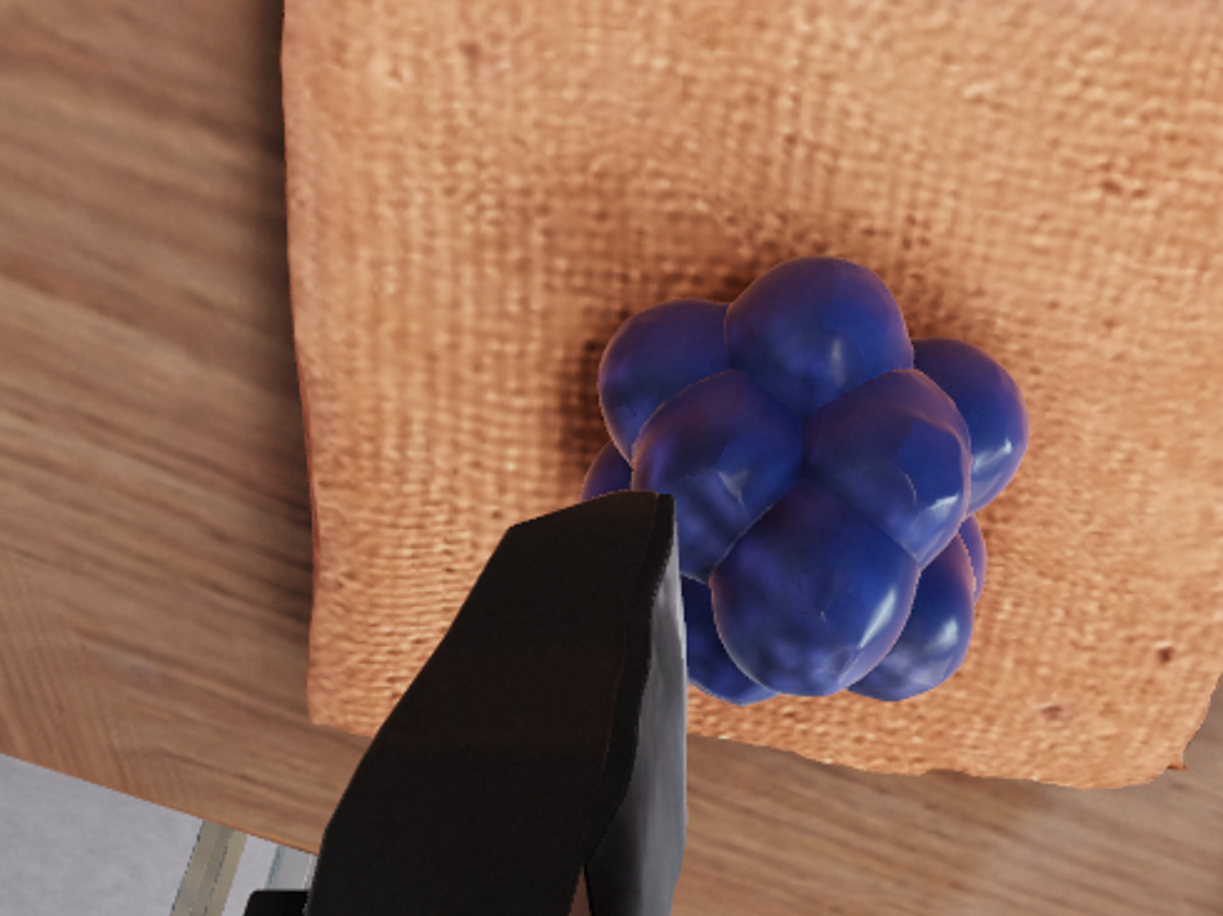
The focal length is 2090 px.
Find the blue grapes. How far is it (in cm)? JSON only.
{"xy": [807, 572], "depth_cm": 18.9}
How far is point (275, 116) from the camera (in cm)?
20.5
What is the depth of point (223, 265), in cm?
21.6
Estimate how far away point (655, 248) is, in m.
0.206
